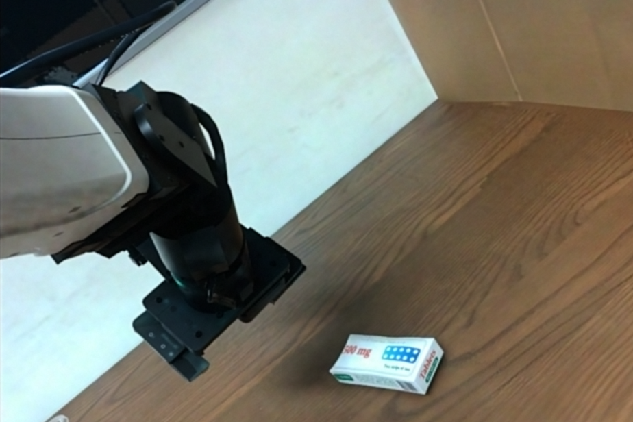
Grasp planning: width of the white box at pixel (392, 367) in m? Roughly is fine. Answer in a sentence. For the white box at pixel (392, 367), the width is 0.05 m.
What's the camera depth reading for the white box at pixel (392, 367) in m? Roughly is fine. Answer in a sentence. The scene depth at the white box at pixel (392, 367) is 0.52 m.
